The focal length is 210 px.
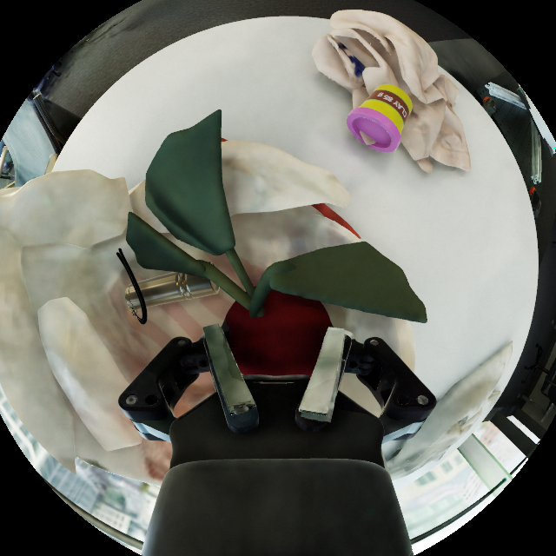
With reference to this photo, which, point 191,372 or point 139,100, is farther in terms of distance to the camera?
point 139,100

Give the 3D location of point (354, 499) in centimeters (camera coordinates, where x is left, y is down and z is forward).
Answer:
(-1.5, 4.5, 2.4)

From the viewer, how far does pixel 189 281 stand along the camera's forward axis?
156 mm

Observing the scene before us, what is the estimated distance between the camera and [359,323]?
5.72 inches

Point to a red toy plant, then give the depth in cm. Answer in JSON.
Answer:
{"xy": [288, 307], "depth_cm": 12.0}

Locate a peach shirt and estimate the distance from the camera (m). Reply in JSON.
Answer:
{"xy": [373, 63], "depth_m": 0.115}

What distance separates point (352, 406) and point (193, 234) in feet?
0.409

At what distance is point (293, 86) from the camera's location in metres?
0.155

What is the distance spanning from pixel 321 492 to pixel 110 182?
0.189m

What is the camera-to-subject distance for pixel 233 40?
136 millimetres

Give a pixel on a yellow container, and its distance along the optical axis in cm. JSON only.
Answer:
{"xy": [387, 103], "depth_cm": 11.5}

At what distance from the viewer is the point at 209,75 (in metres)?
0.147

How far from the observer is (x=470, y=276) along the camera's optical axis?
0.644ft

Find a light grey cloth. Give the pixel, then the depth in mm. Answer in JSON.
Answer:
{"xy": [400, 464], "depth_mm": 213}

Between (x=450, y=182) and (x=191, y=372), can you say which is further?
(x=450, y=182)

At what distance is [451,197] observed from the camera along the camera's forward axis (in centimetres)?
17.9

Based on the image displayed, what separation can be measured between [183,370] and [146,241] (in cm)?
8.9

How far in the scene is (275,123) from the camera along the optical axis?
0.163 meters

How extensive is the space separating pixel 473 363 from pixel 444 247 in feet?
0.721

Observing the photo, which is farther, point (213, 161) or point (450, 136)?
point (450, 136)

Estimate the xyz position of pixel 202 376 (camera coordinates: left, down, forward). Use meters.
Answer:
(0.072, 0.094, 0.180)
